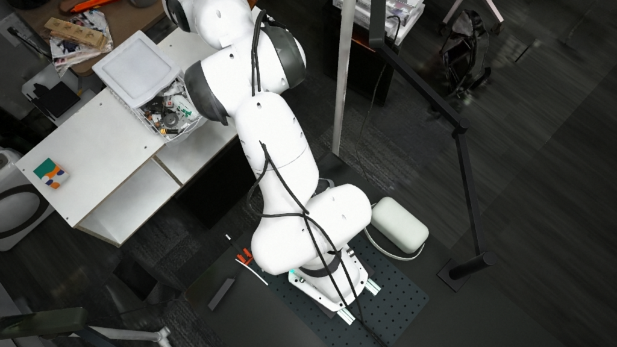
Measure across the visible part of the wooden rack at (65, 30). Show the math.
Real size ≈ 21.5 cm
Edges: (45, 24), (104, 42)
Size in the image = √((104 − 45)² + (42 − 24)²) = 62 px
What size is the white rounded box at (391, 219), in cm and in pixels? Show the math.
Real size ≈ 16.2 cm
Edges: (374, 204), (421, 244)
Size in the image = √((421 − 374)² + (244 − 204)²) = 62 px
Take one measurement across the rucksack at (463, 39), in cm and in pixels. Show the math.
Real size ≈ 38.5 cm
Edges: (461, 12), (467, 89)
Size in the image = √((467 − 461)² + (89 − 12)²) = 77 px
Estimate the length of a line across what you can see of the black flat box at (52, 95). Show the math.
Real size ≈ 15.1 cm
Edges: (39, 109), (65, 83)
Size in the image = √((65 − 39)² + (109 − 83)²) = 37 px
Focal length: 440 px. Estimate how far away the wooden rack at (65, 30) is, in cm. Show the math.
Depth = focal length × real size / size in the image = 440 × 21.5 / 62 = 152.6 cm
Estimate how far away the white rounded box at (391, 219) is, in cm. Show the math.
Depth = focal length × real size / size in the image = 440 × 16.2 / 62 = 115.0 cm
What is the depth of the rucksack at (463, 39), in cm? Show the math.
Depth = focal length × real size / size in the image = 440 × 38.5 / 77 = 220.0 cm
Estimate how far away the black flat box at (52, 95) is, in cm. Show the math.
Depth = focal length × real size / size in the image = 440 × 15.1 / 37 = 179.6 cm
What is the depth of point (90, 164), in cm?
135.6
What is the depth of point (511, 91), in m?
2.346
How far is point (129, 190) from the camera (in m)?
1.646
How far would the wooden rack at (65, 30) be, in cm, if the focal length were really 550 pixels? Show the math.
Depth = focal length × real size / size in the image = 550 × 21.5 / 62 = 190.7 cm
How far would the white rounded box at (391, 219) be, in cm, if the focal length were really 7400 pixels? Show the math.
Depth = focal length × real size / size in the image = 7400 × 16.2 / 62 = 1933.5 cm
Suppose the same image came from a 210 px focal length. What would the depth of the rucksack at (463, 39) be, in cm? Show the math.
Depth = focal length × real size / size in the image = 210 × 38.5 / 77 = 105.0 cm
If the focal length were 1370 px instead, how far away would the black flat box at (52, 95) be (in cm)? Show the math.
Depth = focal length × real size / size in the image = 1370 × 15.1 / 37 = 559.1 cm
